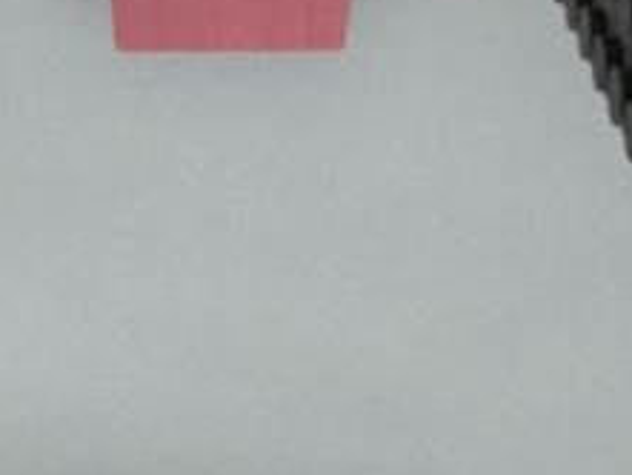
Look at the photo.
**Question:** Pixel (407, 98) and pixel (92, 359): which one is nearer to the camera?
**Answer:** Pixel (407, 98)

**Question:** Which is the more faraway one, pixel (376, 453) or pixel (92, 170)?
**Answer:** Pixel (376, 453)

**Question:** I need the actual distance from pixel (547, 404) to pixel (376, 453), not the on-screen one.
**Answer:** 0.027 m

